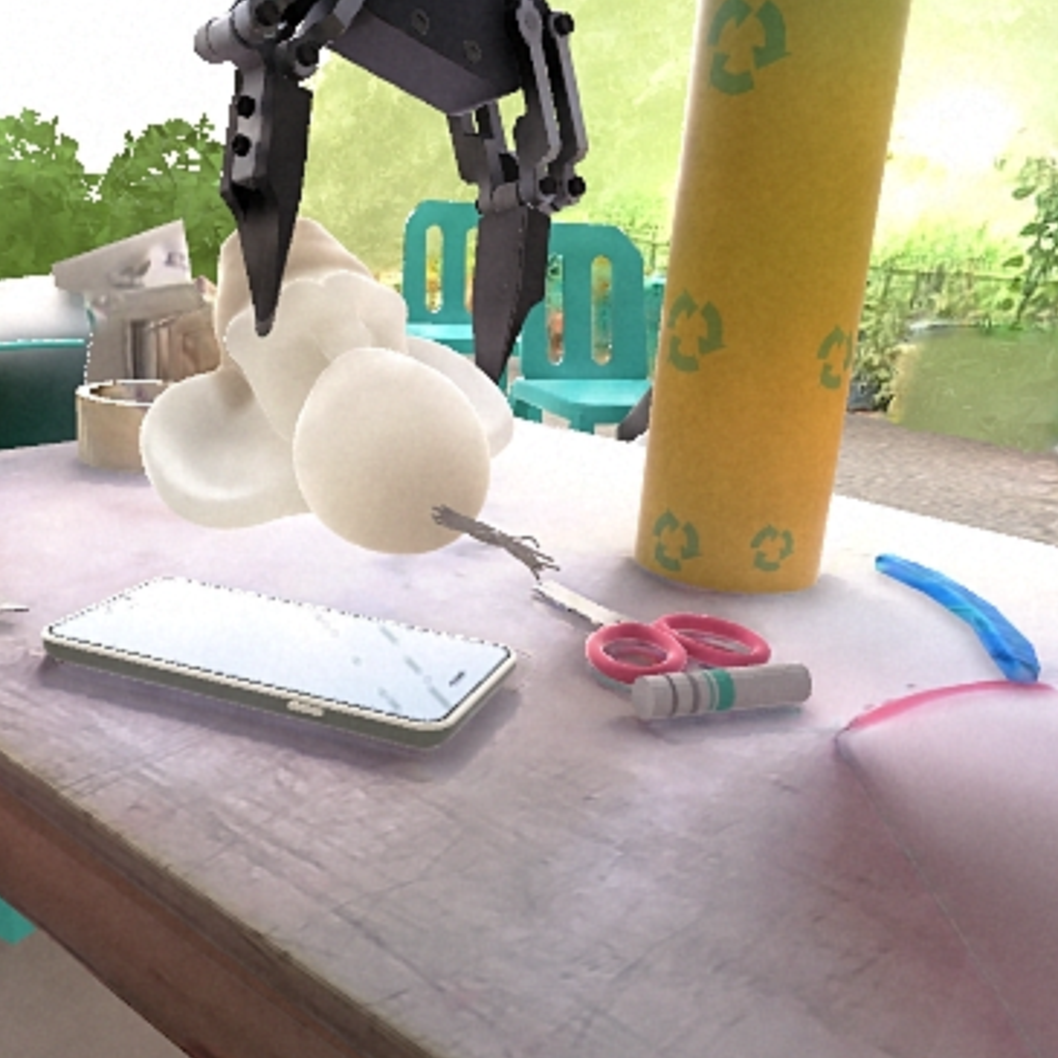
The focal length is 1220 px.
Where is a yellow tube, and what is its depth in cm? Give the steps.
Position in the image: (720, 444)
Edges: (666, 265), (863, 290)
Span in pixels = √((863 - 666)² + (290 - 265)²) = 199 px
True span ≈ 8.8 cm
Depth = focal length × true span / span in pixels = 1220 × 8.8 / 199 = 53.9 cm
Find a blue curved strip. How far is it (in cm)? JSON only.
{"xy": [966, 604], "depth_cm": 54.9}
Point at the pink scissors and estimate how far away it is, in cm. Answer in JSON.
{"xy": [613, 630], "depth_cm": 48.7}
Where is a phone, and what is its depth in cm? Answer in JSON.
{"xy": [259, 633], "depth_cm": 44.4}
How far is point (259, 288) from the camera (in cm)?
30.2
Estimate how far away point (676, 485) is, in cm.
57.1
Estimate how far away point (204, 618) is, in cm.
45.4
